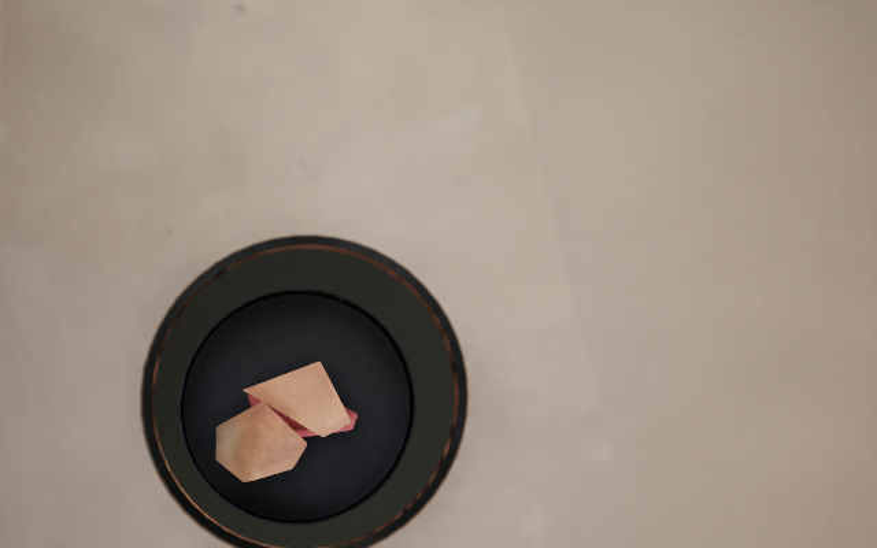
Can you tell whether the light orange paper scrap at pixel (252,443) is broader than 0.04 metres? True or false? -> False.
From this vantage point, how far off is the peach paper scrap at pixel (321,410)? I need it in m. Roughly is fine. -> 0.31 metres.
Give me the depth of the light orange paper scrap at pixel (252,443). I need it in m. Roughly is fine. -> 0.31 metres.
